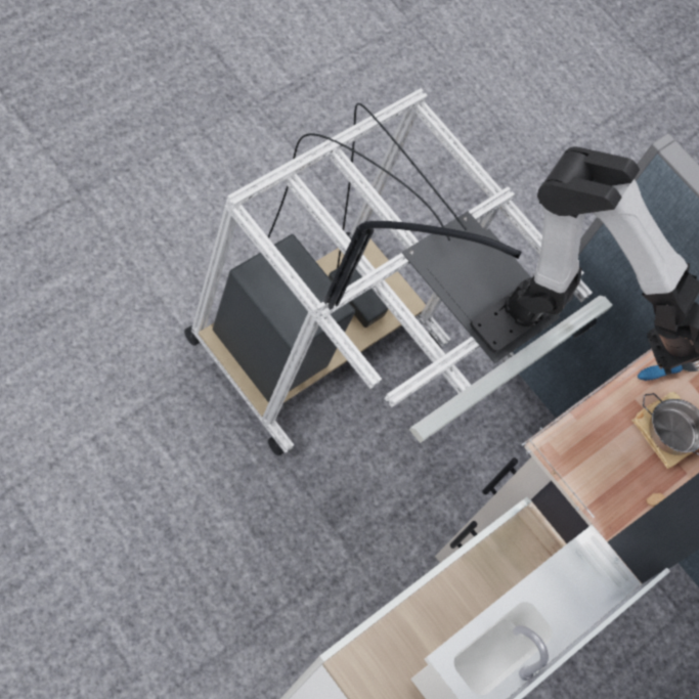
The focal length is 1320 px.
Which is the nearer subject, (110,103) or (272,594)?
(272,594)

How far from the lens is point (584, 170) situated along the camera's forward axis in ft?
6.513

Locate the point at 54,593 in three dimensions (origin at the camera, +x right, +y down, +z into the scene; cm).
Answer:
(-56.7, 46.8, 254.5)

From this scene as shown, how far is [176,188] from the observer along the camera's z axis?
298.6cm

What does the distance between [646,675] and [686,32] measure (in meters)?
1.738

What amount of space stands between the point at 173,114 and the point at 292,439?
84.5 centimetres

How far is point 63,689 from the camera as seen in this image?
8.121 feet

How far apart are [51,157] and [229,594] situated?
106.6 centimetres

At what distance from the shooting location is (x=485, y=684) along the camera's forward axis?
84.30 inches

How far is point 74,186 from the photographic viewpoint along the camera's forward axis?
2.930m

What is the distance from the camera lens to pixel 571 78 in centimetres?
338.6

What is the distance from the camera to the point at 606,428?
2.275 m

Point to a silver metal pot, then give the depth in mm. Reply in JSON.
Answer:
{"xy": [671, 417], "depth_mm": 2302}

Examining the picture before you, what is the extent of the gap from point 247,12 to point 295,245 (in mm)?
927

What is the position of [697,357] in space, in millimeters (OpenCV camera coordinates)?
(569, 13, 2185)

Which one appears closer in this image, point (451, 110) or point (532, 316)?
point (532, 316)

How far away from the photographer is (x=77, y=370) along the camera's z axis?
2.746 metres

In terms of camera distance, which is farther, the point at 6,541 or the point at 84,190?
the point at 84,190
